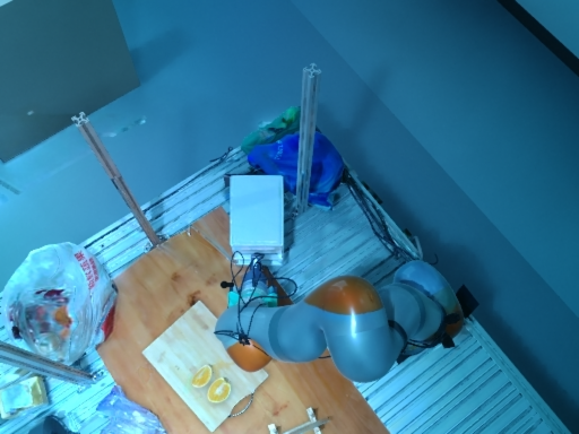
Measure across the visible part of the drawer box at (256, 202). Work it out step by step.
Actual span ≈ 25.3 cm
Edge pixels: (256, 175), (256, 252)
Apparent span = 252 − 175 = 77 px
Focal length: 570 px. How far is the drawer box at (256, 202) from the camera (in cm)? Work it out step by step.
Distance from the camera = focal length × actual span ÷ apparent span = 570 × 25.3 ÷ 77 = 187.3 cm
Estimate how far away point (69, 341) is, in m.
1.699
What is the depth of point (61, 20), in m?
2.397
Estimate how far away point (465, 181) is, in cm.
286.8
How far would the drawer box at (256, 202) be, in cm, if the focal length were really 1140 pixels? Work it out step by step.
Distance from the camera = focal length × actual span ÷ apparent span = 1140 × 25.3 ÷ 77 = 374.6 cm
